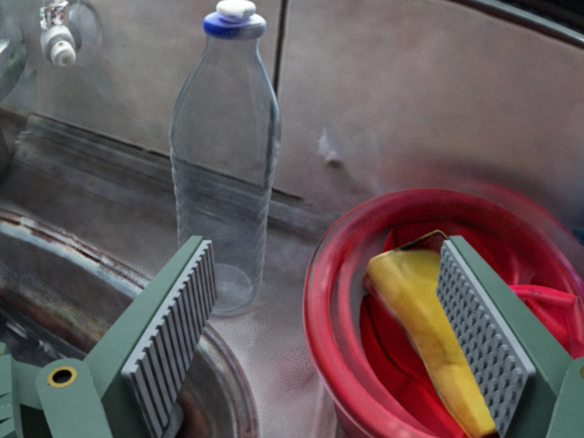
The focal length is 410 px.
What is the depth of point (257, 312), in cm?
30.1
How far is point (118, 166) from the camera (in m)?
0.382
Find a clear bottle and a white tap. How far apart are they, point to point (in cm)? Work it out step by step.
Clear bottle: pixel (228, 89), depth ~ 18.3 cm
White tap: pixel (79, 20), depth ~ 28.9 cm
Gap in the image plane ~ 19.4 cm
Depth gap = 28.9 - 18.3 = 10.6 cm
Total distance = sqrt(gap in the image plane**2 + depth gap**2) = sqrt(19.4**2 + 10.6**2) = 22.1 cm
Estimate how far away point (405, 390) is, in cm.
23.8
